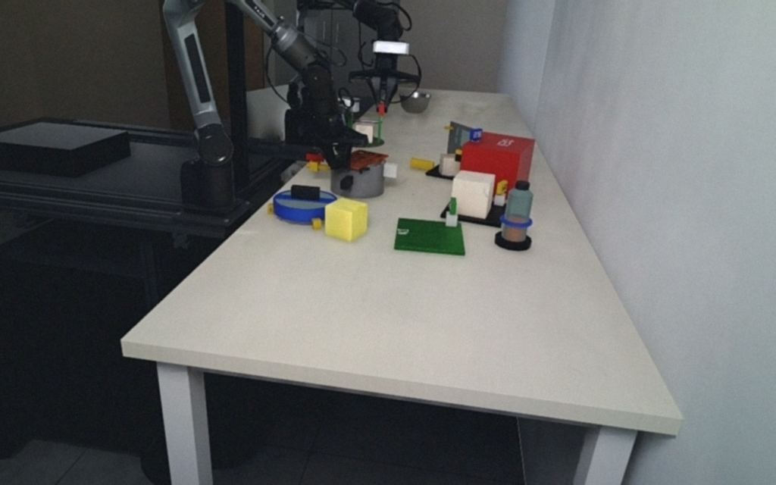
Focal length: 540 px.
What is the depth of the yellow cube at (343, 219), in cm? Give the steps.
Real span ≈ 8.1 cm
Endpoints: (325, 219), (366, 219)
Apparent span = 366 − 325 = 41 px
Depth = focal length × real span / apparent span = 540 × 8.1 / 41 = 106.7 cm
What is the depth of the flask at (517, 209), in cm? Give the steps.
Real span ≈ 13.4 cm
Endpoints: (511, 250), (523, 180)
Apparent span = √((523 − 511)² + (250 − 180)²) = 71 px
Depth = focal length × real span / apparent span = 540 × 13.4 / 71 = 101.9 cm
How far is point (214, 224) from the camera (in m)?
1.019
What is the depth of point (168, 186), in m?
1.287
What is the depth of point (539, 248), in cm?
105.7
